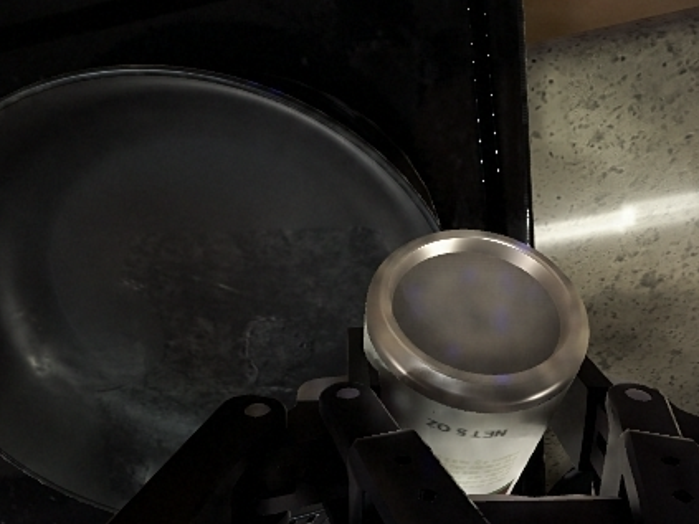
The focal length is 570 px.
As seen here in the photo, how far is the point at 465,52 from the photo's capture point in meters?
0.273

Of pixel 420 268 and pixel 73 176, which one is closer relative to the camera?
pixel 420 268

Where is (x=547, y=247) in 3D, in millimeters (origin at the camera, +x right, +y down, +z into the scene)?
(133, -10, 382)

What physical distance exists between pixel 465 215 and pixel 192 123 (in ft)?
0.494

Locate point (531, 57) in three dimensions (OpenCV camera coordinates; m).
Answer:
(0.103, -0.117, 0.326)

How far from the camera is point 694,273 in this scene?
0.394 metres

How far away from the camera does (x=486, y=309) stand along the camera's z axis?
0.141 meters

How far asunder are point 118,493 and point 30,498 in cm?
14.7

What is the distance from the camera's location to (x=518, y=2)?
9.95 inches

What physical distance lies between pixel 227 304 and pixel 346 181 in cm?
10.2

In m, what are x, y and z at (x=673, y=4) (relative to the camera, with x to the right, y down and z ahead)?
(0.293, -0.233, 0.519)

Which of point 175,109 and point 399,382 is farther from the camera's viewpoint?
point 175,109

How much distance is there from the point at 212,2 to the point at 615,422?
24.1 cm

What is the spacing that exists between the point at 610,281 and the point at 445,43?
0.721ft

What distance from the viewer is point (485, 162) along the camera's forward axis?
0.976 ft

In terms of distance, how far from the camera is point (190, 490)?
90mm

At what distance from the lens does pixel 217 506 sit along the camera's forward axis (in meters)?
0.092

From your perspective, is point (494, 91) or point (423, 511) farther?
point (494, 91)

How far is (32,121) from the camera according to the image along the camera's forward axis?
9.55 inches

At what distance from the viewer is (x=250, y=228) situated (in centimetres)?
30.0

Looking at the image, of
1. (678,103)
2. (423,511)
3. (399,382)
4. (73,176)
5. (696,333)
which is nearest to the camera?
(423,511)

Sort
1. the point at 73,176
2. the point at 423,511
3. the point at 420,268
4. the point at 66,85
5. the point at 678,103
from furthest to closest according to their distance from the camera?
the point at 678,103 > the point at 73,176 > the point at 66,85 > the point at 420,268 > the point at 423,511

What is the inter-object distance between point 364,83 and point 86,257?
0.570ft
